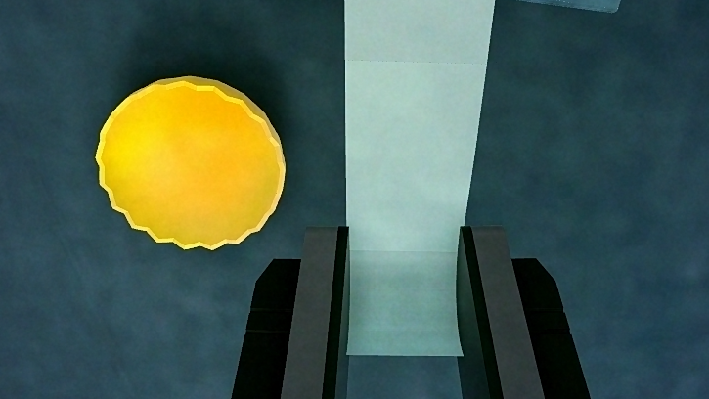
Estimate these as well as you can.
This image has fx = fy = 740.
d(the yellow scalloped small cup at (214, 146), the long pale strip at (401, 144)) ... 114 mm
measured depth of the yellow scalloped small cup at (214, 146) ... 208 mm
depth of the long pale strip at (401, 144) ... 104 mm
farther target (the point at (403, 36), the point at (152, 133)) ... the point at (152, 133)
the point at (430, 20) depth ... 92 mm
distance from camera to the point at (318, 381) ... 92 mm
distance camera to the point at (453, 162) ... 106 mm
